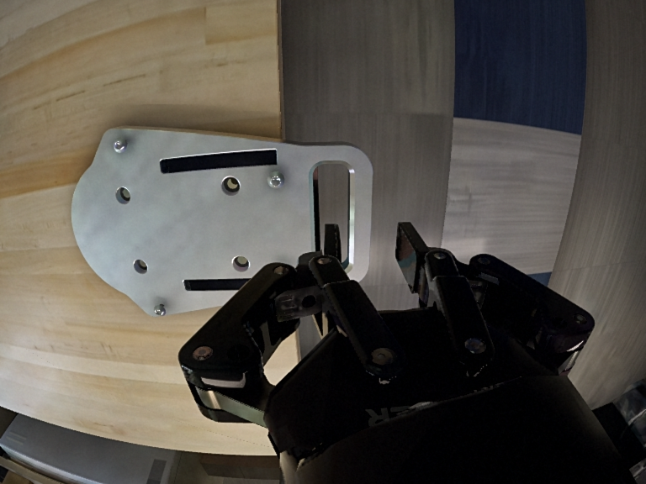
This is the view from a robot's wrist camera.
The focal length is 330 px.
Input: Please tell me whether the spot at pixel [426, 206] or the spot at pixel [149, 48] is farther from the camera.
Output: The spot at pixel [426, 206] is deeper.
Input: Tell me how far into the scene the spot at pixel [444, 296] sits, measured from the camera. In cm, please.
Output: Depth: 9.7 centimeters.
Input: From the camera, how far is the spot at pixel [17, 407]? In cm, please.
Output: It's about 42.5 centimeters away.
